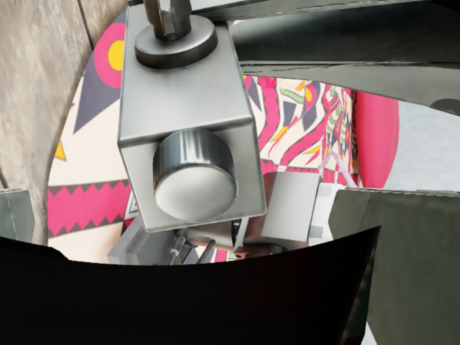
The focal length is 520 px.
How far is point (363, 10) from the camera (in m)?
0.168
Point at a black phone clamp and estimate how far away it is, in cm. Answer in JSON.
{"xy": [169, 103], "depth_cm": 12.1}
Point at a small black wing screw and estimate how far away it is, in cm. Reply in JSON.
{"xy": [170, 24], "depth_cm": 12.3}
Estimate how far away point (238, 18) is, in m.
0.146
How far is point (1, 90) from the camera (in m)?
0.373
